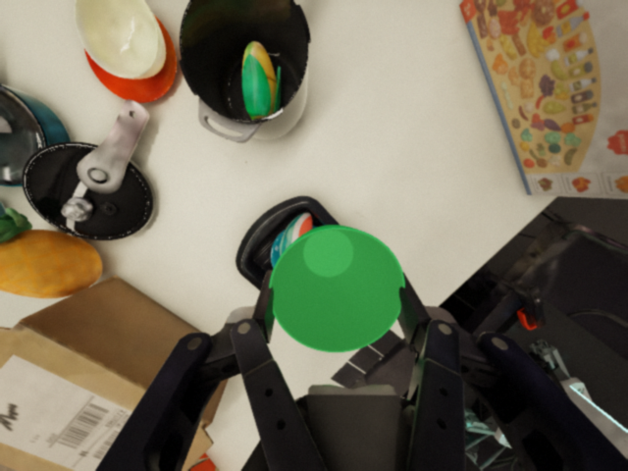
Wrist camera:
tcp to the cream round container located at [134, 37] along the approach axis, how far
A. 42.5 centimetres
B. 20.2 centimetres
B.
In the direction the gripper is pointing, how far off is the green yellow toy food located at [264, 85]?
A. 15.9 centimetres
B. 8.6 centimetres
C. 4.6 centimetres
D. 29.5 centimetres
A.
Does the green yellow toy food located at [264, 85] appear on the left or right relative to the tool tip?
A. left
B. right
A.
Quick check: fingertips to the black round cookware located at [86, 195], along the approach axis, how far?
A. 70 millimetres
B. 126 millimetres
B.
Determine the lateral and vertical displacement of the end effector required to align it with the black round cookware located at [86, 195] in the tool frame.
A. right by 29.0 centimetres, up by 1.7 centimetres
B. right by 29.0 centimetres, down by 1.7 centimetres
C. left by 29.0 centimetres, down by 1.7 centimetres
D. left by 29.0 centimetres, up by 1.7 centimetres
D.
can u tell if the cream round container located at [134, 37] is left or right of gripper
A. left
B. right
A.
